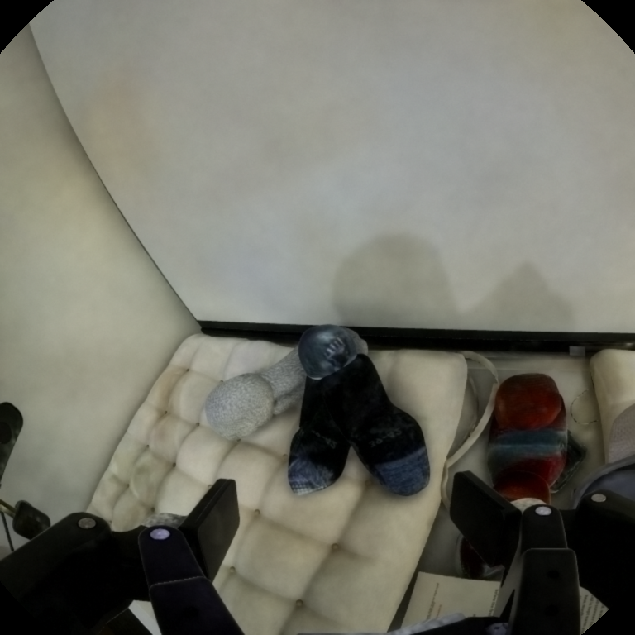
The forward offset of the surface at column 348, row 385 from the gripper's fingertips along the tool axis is 0.13 m.
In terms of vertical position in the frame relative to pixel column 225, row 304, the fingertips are further down.
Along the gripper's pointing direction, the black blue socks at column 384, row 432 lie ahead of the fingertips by 0.11 m.
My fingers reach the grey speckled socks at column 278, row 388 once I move 0.05 m to the left, 0.02 m up and 0.17 m forward.
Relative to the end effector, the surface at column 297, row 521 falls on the left.
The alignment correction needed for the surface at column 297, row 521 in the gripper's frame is 0.03 m to the left and 0.08 m down.
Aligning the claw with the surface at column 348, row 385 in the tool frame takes 0.01 m to the right and 0.03 m up.
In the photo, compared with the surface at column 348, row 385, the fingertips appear lower.
